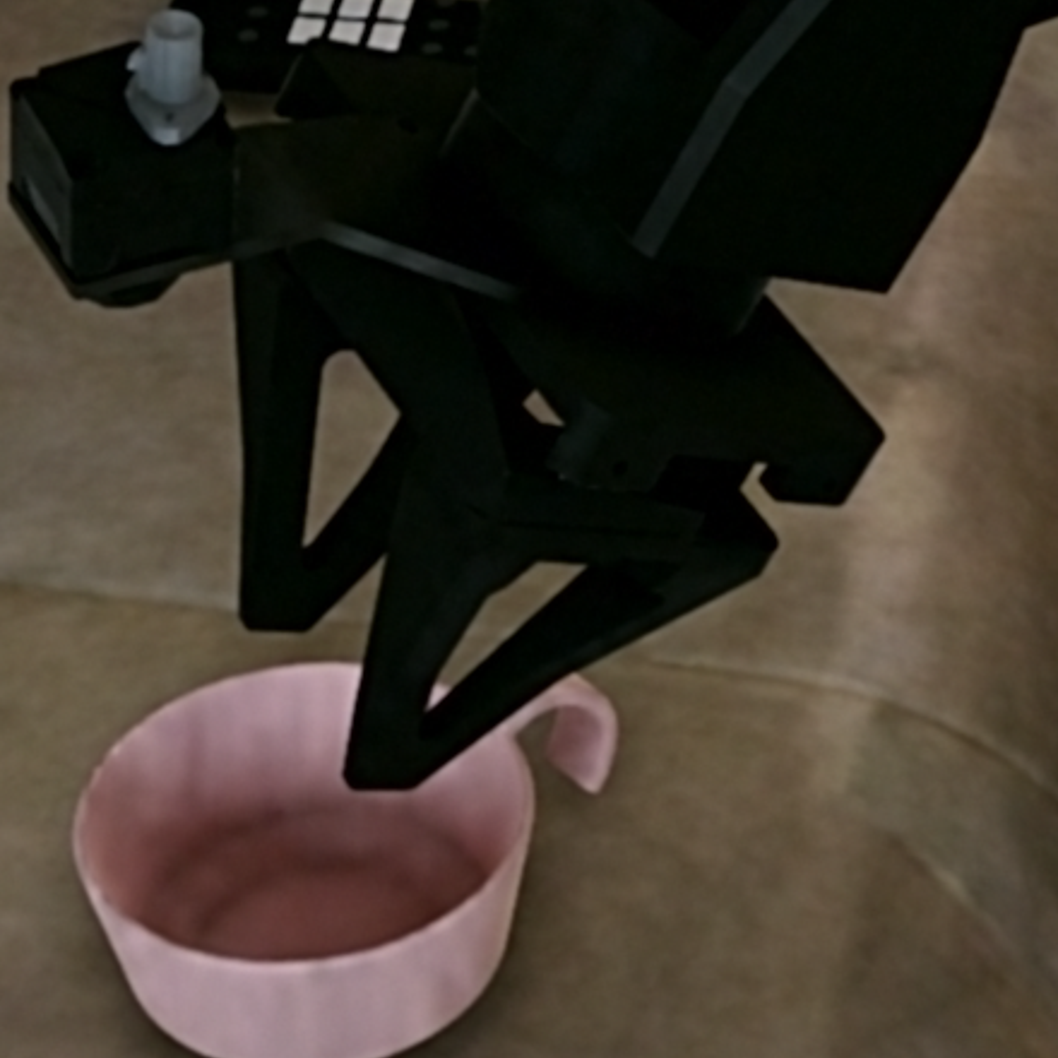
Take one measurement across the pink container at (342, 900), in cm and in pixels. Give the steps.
Real size ≈ 8.1 cm
Opposite edges: (79, 868), (521, 868)
Size in the image = 521 - 79 = 442 px
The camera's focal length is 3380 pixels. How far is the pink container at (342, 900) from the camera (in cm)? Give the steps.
Depth = focal length × real size / size in the image = 3380 × 8.1 / 442 = 61.9 cm
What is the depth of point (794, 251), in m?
0.52
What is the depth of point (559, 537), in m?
0.52
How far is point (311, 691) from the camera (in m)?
0.66
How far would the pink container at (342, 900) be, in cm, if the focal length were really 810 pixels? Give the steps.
Depth = focal length × real size / size in the image = 810 × 8.1 / 442 = 14.8 cm
